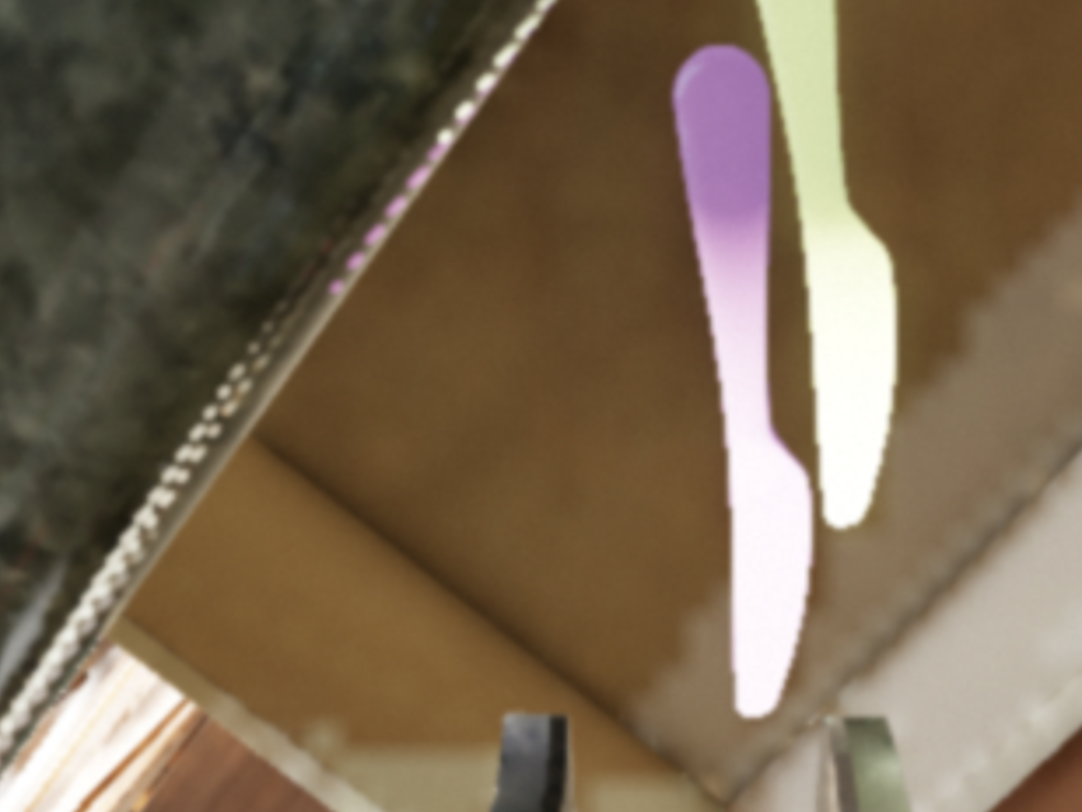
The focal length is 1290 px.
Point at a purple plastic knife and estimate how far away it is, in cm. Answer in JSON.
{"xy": [737, 208], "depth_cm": 30.6}
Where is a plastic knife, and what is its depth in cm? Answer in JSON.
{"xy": [852, 309], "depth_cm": 31.3}
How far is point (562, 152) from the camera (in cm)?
31.6
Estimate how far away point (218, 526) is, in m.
0.311
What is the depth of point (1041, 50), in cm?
29.3
